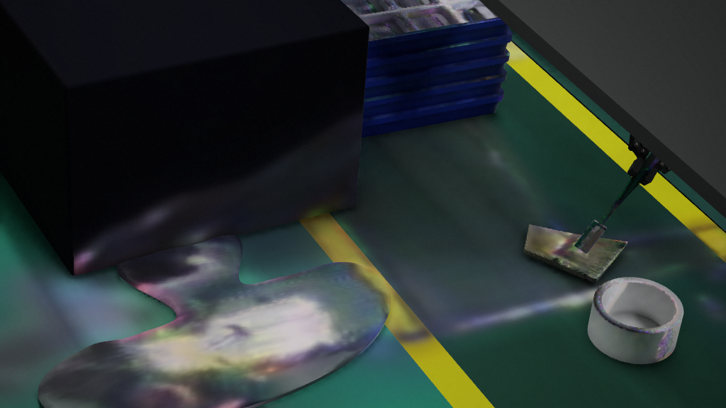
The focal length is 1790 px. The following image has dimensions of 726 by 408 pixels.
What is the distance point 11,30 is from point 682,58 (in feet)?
2.562

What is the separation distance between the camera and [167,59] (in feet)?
6.226

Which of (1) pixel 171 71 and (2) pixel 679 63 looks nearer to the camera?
(2) pixel 679 63

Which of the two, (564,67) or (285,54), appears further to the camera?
(285,54)

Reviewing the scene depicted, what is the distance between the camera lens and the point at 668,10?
63.64 inches

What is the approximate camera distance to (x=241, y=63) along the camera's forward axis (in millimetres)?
1930

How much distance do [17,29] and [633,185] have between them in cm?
70.0

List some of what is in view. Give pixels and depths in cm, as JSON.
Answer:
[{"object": "long thin flat bar", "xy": [583, 243], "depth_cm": 204.0}, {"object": "white cup", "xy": [644, 326], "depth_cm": 198.8}]

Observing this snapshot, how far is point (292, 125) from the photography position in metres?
2.012

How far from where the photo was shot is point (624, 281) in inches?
77.95

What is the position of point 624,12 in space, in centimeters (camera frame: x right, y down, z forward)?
(23.5, -17.3, 160.8)

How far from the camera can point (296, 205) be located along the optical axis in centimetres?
208.1

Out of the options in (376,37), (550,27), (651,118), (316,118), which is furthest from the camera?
(376,37)

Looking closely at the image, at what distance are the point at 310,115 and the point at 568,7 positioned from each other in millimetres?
482

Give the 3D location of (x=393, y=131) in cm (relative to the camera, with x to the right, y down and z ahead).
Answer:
(3.9, -9.3, 227.6)

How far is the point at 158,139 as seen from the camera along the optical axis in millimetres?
1932

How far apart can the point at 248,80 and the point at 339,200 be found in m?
0.231

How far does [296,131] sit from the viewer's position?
2.020 meters
